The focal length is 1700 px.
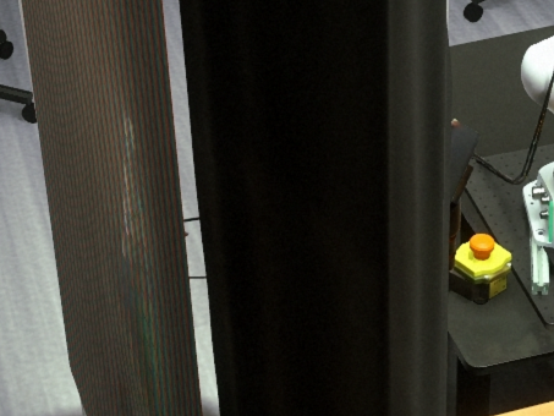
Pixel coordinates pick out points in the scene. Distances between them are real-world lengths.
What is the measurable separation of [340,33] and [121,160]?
0.680m

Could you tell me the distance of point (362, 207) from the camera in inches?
70.04

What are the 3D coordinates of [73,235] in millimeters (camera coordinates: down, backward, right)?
(49, -3022, -361)

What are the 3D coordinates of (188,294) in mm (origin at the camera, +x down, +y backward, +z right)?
(101, -1989, -103)

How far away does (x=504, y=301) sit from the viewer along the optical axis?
8.970ft

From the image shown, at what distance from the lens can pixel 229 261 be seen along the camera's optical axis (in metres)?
2.179

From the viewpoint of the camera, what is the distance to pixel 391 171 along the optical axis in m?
1.654

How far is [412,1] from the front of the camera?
138.1 centimetres

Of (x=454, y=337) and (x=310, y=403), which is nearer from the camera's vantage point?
(x=310, y=403)

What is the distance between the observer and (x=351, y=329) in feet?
6.308

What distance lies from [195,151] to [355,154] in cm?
45.4

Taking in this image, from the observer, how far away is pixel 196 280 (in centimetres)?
414.8

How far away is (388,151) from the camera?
5.477ft

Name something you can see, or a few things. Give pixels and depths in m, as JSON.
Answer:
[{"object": "stop button", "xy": [487, 264], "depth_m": 2.714}]

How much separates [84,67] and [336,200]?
2.371 ft

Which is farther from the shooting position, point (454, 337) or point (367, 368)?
point (454, 337)

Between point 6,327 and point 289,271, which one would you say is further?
point 6,327

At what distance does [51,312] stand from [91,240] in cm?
130.1
